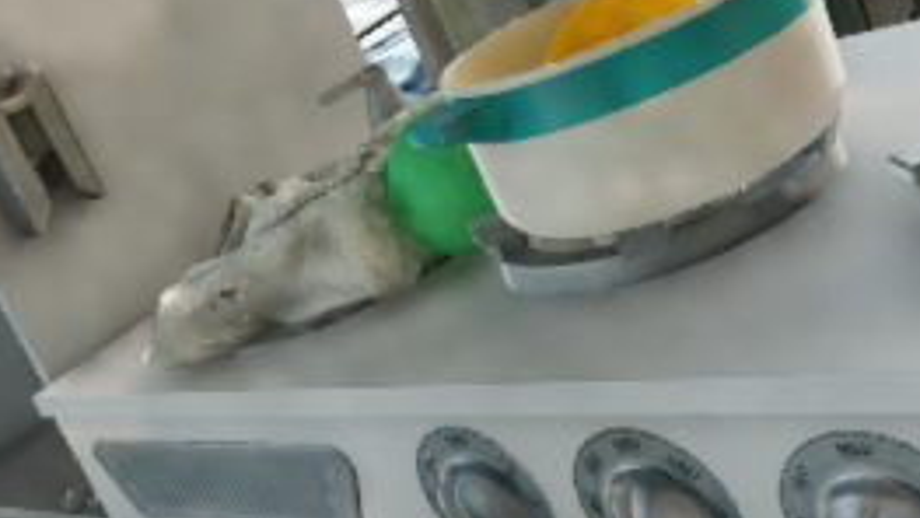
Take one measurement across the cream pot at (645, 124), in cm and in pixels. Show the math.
True span ~ 11.6 cm
Edges: (476, 166), (828, 15)
Span in pixels = sqrt((828 - 476)**2 + (166 - 15)**2) = 383 px
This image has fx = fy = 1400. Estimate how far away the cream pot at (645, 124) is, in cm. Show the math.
Depth = focal length * true span / span in pixels = 1400 * 11.6 / 383 = 42.4 cm
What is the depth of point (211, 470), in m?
0.62
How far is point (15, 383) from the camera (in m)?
0.97
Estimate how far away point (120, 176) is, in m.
0.74
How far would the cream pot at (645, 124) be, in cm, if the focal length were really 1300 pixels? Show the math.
Depth = focal length * true span / span in pixels = 1300 * 11.6 / 383 = 39.4 cm
